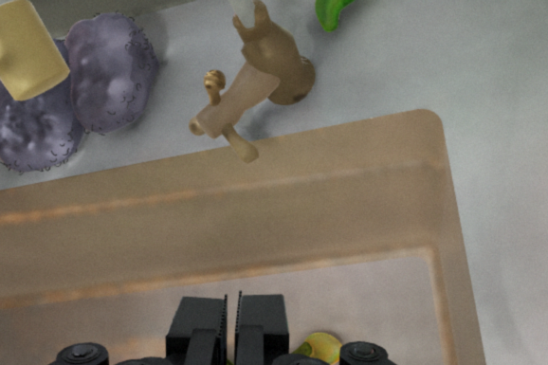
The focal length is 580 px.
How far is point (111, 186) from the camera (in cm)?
36.4
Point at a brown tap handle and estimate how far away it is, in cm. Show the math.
Pixel: (231, 135)
Endpoints: (222, 128), (255, 161)
Span in pixels = √((255 − 222)² + (161 − 128)²) = 47 px
Real span ≈ 2.3 cm
Distance from the camera = focal length × real span ÷ span in pixels = 580 × 2.3 ÷ 47 = 28.4 cm
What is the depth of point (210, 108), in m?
0.289
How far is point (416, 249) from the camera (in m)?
0.467
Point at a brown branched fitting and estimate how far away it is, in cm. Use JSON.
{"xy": [269, 43], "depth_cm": 28.3}
